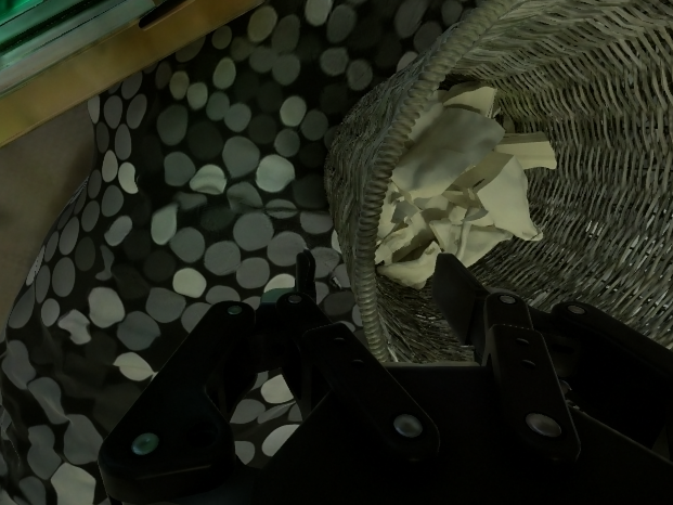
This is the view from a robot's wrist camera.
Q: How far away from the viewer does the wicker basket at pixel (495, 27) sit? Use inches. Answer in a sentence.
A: From where the picture was taken, the wicker basket at pixel (495, 27) is about 9.4 inches away.
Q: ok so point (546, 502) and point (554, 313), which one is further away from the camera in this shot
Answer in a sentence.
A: Of point (546, 502) and point (554, 313), the camera is farther from point (554, 313).
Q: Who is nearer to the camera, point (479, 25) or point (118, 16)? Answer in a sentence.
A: Between point (479, 25) and point (118, 16), the lens is nearest to point (479, 25).
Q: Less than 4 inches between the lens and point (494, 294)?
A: no
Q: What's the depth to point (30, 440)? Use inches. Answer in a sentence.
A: Along the camera's viewing axis, point (30, 440) is 22.1 inches out.
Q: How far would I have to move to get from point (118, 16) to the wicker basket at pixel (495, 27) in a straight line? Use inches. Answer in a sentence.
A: The real-world distance between point (118, 16) and the wicker basket at pixel (495, 27) is approximately 11.3 inches.
